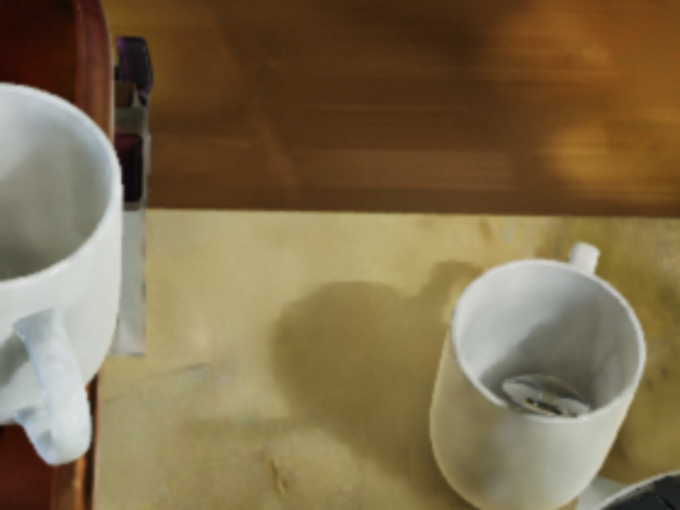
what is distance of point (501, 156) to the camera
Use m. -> 2.1 m
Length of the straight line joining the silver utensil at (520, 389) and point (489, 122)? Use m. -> 1.4 m
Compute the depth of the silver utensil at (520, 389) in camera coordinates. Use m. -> 0.8 m
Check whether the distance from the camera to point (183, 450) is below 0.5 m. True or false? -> false
